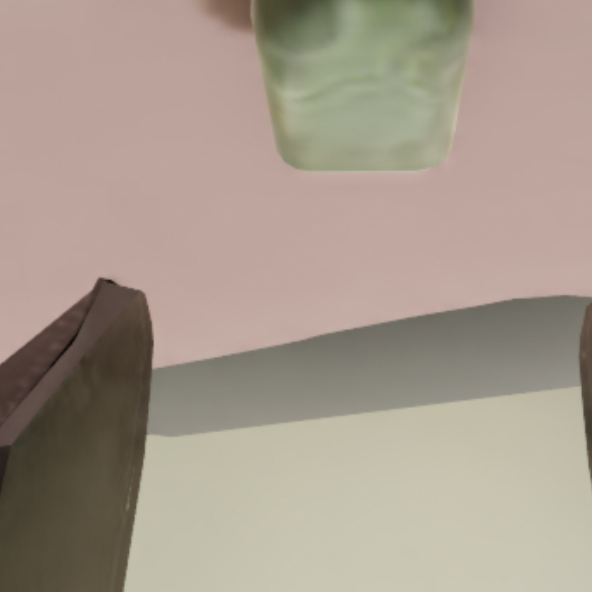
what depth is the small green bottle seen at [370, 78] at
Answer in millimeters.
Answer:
153
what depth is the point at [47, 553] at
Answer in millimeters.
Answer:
106
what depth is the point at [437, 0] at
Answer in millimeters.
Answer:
138
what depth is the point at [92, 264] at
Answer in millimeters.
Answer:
319
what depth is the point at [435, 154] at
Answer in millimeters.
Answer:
180
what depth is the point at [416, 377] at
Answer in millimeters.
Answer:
493
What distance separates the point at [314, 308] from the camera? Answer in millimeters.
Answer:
359
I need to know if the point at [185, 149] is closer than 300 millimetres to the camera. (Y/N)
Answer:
Y
